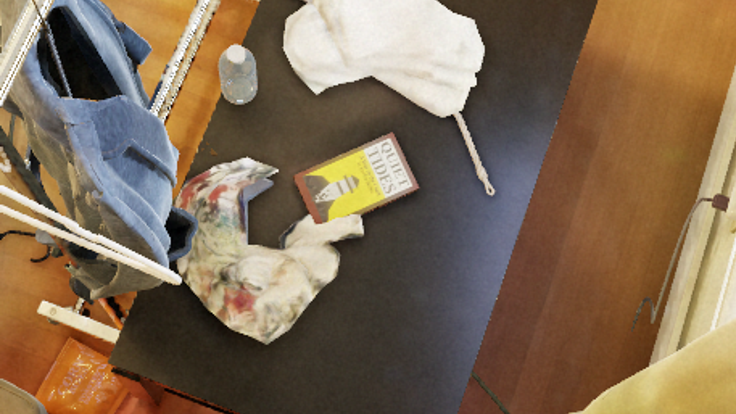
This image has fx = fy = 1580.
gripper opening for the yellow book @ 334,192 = 0.1 m.
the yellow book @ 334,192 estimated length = 0.2 m.
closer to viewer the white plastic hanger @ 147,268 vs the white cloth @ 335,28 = The white plastic hanger.
